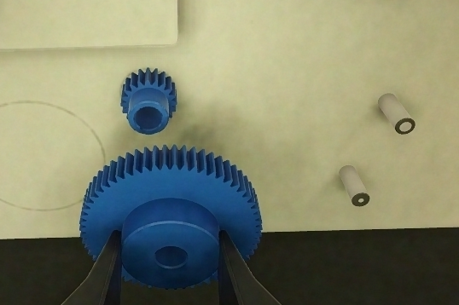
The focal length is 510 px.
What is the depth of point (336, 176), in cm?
23.8
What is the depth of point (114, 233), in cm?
16.8
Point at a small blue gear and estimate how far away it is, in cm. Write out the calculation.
Pixel: (143, 112)
Opposite edges: (145, 134), (152, 72)
Span in the image = √((152 - 145)² + (134 - 72)²) = 62 px
Actual span ≈ 2.6 cm
Distance from the camera = focal length × actual span / span in the image = 510 × 2.6 / 62 = 21.4 cm
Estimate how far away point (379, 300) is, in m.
0.294
